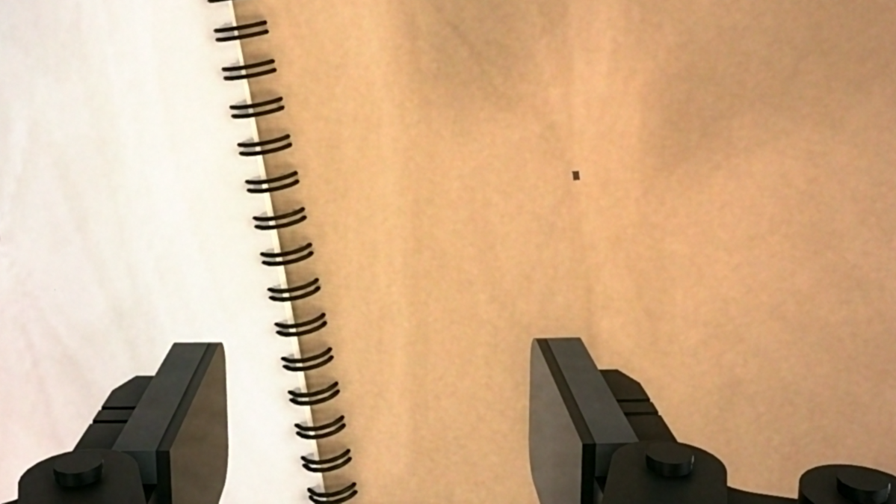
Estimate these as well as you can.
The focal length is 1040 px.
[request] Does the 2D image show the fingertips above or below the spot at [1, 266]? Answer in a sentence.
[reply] The fingertips appear below the spot at [1, 266] in the 2D image.
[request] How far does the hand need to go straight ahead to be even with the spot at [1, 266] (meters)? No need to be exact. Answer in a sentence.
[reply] The axial distance from the jaws to the spot at [1, 266] is 0.11 m.
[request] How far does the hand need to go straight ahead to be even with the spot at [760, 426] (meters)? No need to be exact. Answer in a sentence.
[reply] The axial distance from the jaws to the spot at [760, 426] is 0.06 m.
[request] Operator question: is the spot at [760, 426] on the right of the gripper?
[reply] yes
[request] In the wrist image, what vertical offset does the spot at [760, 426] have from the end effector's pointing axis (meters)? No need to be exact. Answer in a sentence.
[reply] On the wrist cam picture, the spot at [760, 426] is away from where the fingers aim, vertically, by 0.03 m down.
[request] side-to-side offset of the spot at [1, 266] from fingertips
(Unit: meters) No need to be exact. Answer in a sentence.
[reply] Relative to the jaws, the side-to-side position of the spot at [1, 266] is 0.09 m to the left.
